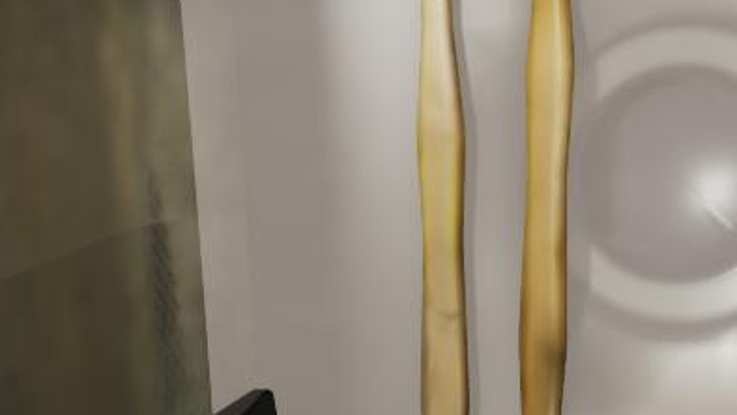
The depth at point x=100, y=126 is 201 millimetres.
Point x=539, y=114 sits 197 millimetres from the camera.
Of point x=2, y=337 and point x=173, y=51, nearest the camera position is point x=2, y=337.
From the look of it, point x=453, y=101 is 199 millimetres from the camera.
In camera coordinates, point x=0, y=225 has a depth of 173 millimetres.
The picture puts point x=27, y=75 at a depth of 178 millimetres.
